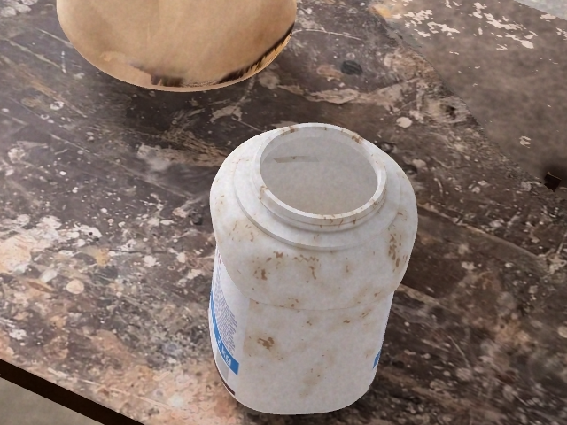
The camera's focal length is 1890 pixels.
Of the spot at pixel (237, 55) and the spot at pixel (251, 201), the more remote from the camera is the spot at pixel (237, 55).
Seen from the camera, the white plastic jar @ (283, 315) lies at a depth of 3.8 feet.
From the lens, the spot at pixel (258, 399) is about 4.0 feet away.
